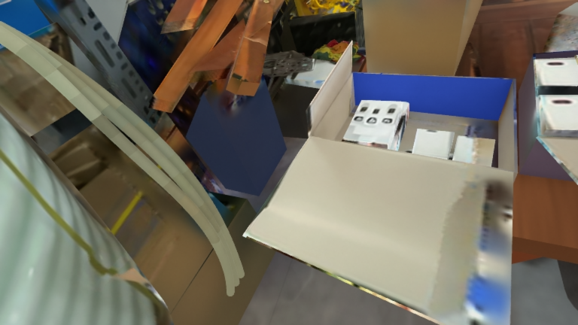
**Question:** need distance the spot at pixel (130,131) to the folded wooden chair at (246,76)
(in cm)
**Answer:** 20.4 centimeters

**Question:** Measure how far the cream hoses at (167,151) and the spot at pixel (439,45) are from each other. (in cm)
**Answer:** 41.3 centimeters

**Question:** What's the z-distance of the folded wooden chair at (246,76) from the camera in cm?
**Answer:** 38.9 centimeters

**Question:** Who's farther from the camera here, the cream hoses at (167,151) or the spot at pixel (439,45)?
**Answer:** the cream hoses at (167,151)

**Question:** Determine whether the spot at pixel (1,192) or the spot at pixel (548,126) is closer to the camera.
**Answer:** the spot at pixel (548,126)

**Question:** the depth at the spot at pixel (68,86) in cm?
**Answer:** 36.7 centimeters

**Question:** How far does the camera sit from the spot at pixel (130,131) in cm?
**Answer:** 42.2 centimeters

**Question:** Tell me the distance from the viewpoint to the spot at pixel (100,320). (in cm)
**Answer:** 27.7 centimeters

